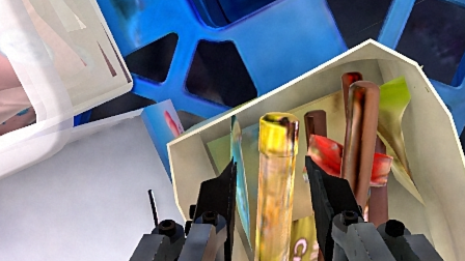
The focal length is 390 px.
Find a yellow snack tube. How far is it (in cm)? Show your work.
Pixel: (268, 253)
Opposite edges: (258, 196), (292, 198)
Size in the image = sqrt((292 - 258)^2 + (198 - 196)^2) = 34 px
Physical size: about 2.2 cm
Depth = focal length * physical size / size in the image = 390 * 2.2 / 34 = 25.2 cm
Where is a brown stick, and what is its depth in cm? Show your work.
Pixel: (357, 121)
Opposite edges: (343, 146), (374, 150)
Size in the image = sqrt((374 - 343)^2 + (150 - 146)^2) = 31 px
Physical size: about 1.8 cm
Depth = focal length * physical size / size in the image = 390 * 1.8 / 31 = 22.6 cm
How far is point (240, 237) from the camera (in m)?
0.310
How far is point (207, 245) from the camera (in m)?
0.103
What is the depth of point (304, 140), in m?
0.276
